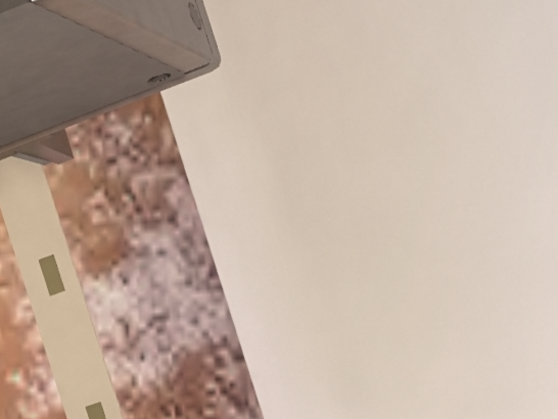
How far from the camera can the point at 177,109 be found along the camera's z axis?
0.519m

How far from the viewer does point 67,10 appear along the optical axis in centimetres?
33.5

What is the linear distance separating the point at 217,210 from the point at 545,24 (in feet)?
0.292

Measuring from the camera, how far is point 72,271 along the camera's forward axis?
0.496m

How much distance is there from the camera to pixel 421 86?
19.81 inches

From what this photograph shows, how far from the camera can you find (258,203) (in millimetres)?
513

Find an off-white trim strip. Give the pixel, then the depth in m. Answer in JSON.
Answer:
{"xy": [72, 365], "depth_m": 0.495}

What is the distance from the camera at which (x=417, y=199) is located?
503 mm

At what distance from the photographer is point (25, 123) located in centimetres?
39.5

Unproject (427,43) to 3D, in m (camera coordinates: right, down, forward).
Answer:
(0.035, -0.039, 0.503)

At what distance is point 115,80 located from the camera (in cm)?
38.6

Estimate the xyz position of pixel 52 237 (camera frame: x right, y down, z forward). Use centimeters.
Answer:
(-5.3, 0.7, 49.8)
